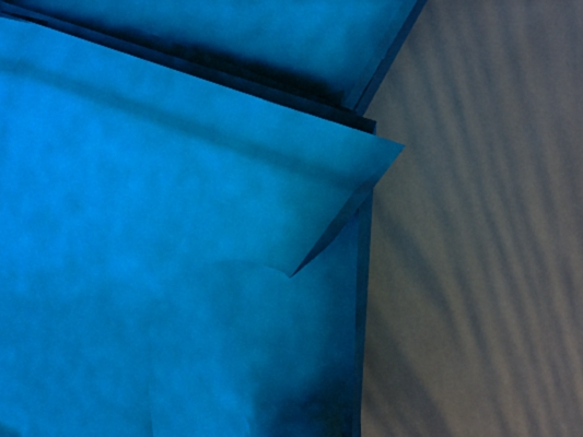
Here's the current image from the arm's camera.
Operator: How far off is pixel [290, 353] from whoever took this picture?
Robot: approximately 0.088 m
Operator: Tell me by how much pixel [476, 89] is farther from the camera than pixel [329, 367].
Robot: approximately 0.049 m
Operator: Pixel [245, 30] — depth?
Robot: approximately 0.099 m
